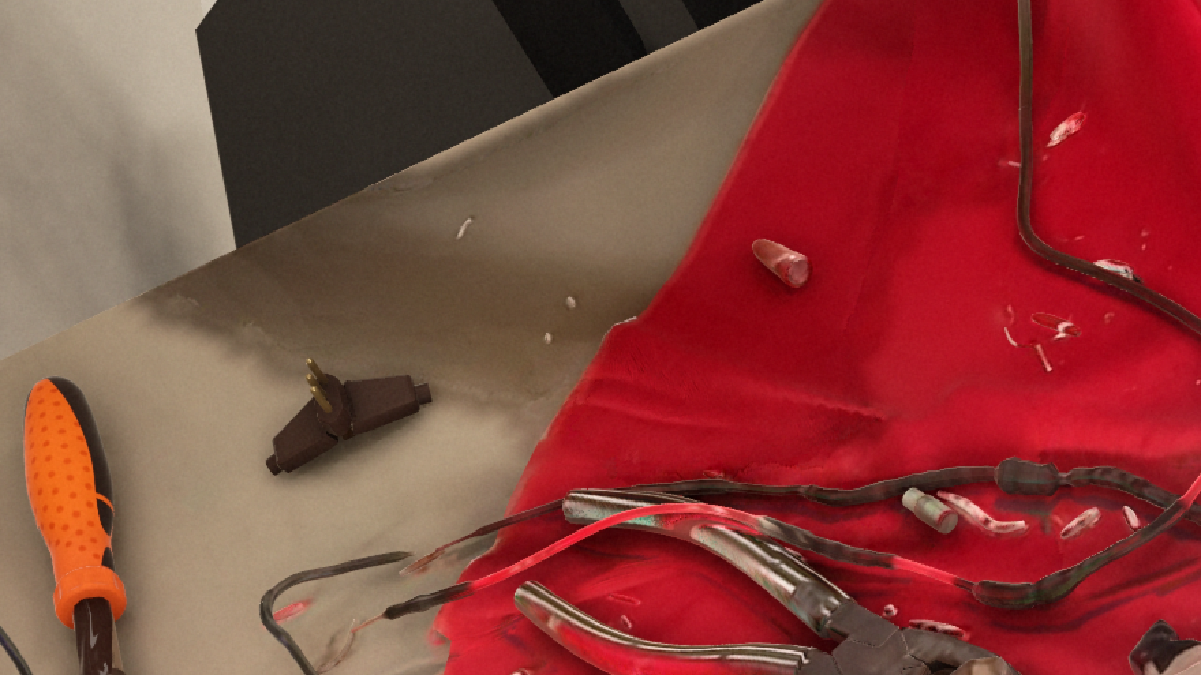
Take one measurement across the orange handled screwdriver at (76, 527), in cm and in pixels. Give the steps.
Actual size ≈ 2.7 cm
Edge pixels: (41, 533), (113, 521)
Apparent size = √((113 − 41)² + (533 − 521)²) = 73 px
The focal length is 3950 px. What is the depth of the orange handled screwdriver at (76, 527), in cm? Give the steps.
Depth = focal length × actual size / apparent size = 3950 × 2.7 / 73 = 146.1 cm
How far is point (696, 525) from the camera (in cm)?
136.8
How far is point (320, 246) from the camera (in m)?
1.56
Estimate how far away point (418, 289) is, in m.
1.52
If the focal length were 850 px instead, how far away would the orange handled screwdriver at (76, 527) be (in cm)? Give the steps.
Depth = focal length × actual size / apparent size = 850 × 2.7 / 73 = 31.4 cm
